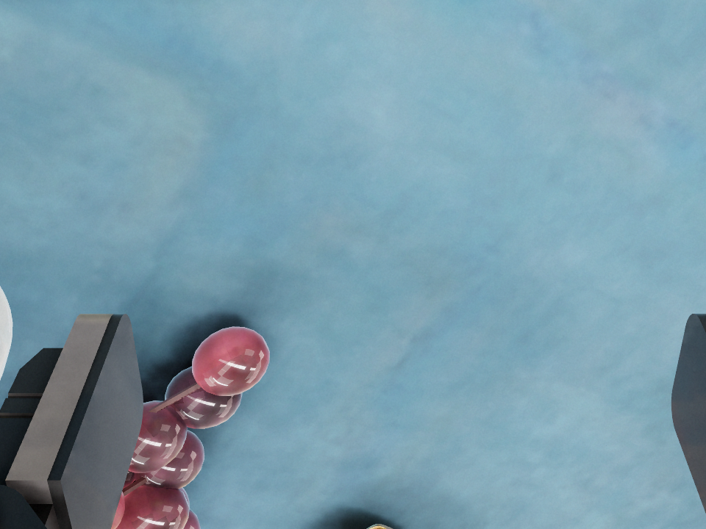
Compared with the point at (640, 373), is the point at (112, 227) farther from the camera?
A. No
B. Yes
A.
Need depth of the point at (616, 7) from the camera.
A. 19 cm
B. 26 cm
B.
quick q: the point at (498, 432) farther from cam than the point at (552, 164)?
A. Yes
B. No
A.
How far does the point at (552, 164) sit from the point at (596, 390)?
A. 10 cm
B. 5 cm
A.
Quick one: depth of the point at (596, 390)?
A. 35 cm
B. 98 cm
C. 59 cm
A.
